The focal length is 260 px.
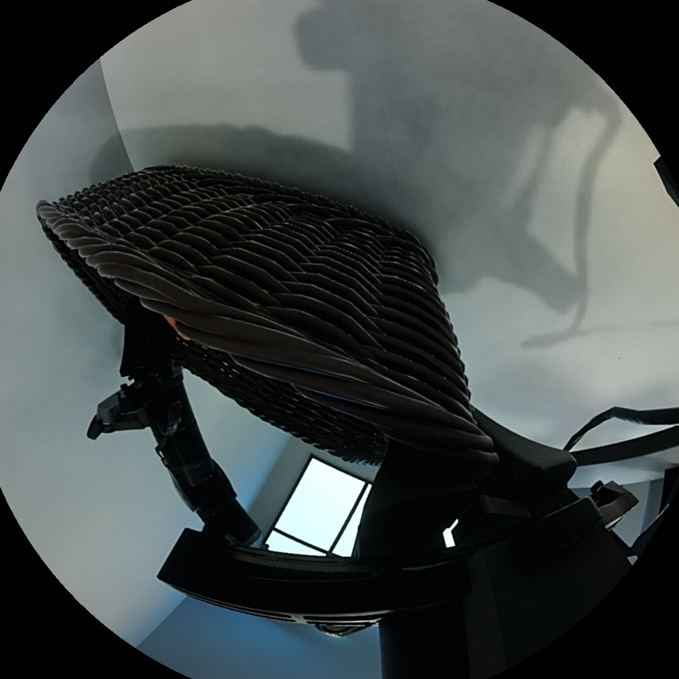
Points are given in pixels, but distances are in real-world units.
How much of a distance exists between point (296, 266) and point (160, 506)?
0.803 m

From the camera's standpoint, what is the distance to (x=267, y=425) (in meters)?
1.409

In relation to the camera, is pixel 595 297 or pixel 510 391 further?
pixel 510 391

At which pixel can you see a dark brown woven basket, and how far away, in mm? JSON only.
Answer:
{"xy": [382, 357], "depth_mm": 59}

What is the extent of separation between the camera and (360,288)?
72 mm

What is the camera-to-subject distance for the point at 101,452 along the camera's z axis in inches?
9.89

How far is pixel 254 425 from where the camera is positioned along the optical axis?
112.2cm

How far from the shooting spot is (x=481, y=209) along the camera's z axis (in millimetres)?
87

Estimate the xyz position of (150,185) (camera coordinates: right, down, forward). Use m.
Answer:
(-0.103, -0.084, 0.094)

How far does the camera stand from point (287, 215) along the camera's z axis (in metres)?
0.099

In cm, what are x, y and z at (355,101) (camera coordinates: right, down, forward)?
(0.6, -9.5, 7.0)

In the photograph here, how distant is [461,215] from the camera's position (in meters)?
0.095

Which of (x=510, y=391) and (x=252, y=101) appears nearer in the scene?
(x=252, y=101)

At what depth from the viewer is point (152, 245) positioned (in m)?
0.063

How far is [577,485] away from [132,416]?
720 millimetres

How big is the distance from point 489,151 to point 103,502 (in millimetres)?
654

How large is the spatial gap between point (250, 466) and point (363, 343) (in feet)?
5.715

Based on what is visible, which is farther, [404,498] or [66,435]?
[66,435]
